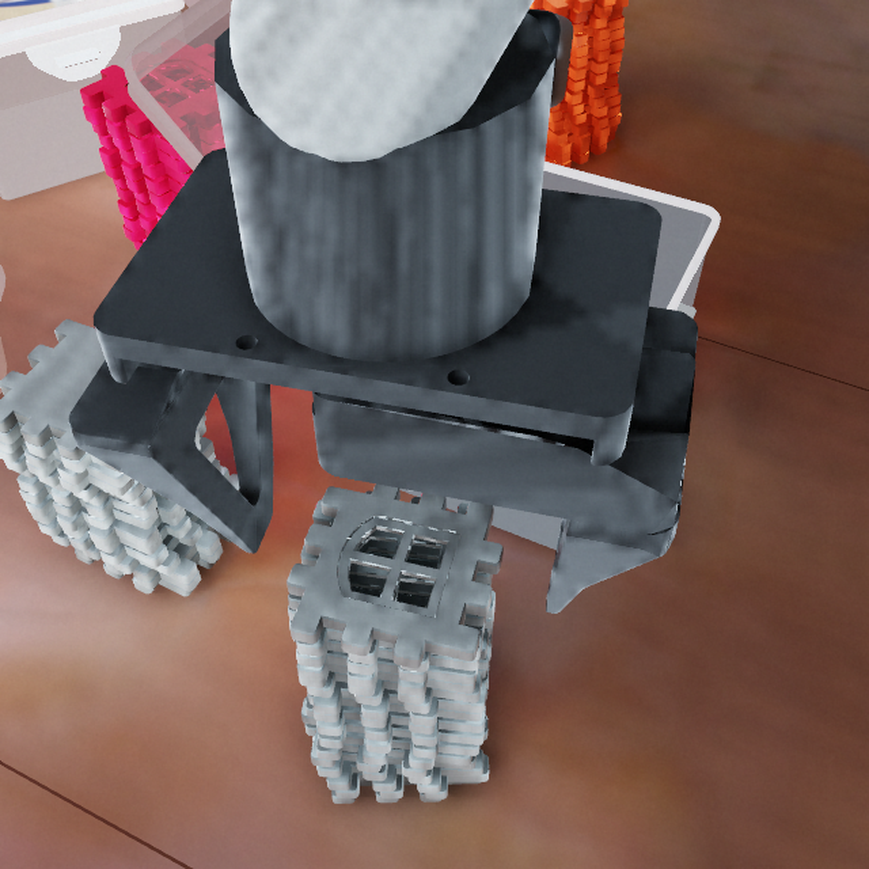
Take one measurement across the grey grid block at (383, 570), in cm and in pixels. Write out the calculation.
Actual size ≈ 5.4 cm
Opposite edges: (306, 552), (491, 596)
Size in pixels = √((491 − 306)² + (596 − 552)²) = 190 px
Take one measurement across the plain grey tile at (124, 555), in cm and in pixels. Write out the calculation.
Actual size ≈ 2.3 cm
Opposite edges: (100, 555), (168, 555)
Size in pixels = 168 − 100 = 68 px
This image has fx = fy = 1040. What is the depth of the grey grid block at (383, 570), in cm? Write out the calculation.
Distance from the camera = focal length × actual size / size in pixels = 1040 × 5.4 / 190 = 29.6 cm
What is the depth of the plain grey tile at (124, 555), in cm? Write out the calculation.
Distance from the camera = focal length × actual size / size in pixels = 1040 × 2.3 / 68 = 35.2 cm
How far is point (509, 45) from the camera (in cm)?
17.5
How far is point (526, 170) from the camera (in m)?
0.174
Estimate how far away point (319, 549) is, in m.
0.289
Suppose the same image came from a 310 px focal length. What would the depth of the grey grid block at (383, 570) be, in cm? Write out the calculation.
Distance from the camera = focal length × actual size / size in pixels = 310 × 5.4 / 190 = 8.8 cm
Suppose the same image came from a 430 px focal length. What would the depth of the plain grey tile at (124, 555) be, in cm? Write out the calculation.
Distance from the camera = focal length × actual size / size in pixels = 430 × 2.3 / 68 = 14.5 cm
